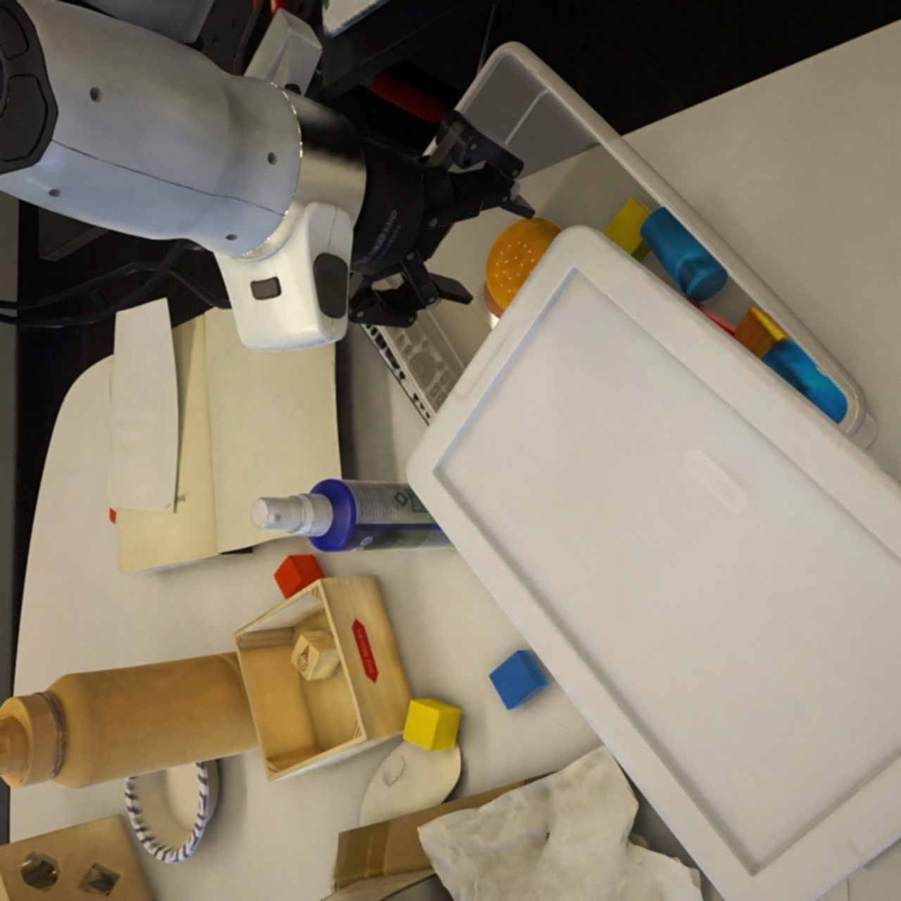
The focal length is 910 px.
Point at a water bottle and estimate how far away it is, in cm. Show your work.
Location: (167, 726)
Edges: (132, 666), (155, 771)
Size in the image = sqrt((155 - 132)**2 + (771 - 666)**2) = 107 px
True size ~ 8.9 cm
Distance from the camera = focal length * true size / size in the image = 910 * 8.9 / 107 = 75.7 cm
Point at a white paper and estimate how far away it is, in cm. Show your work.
Location: (142, 447)
Edges: (140, 510), (150, 302)
Size in the image = sqrt((150 - 140)**2 + (510 - 302)**2) = 208 px
True size ~ 21.8 cm
Distance from the camera = focal length * true size / size in the image = 910 * 21.8 / 208 = 95.4 cm
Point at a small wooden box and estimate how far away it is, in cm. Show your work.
Location: (365, 717)
Edges: (294, 594), (346, 758)
Size in the image = sqrt((346 - 294)**2 + (758 - 594)**2) = 172 px
True size ~ 13.8 cm
Distance from the camera = focal length * true size / size in the image = 910 * 13.8 / 172 = 73.0 cm
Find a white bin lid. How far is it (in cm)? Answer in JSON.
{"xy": [583, 407], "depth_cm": 51.1}
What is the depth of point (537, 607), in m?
0.522
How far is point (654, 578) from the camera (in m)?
0.478
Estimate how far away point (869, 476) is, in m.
0.403
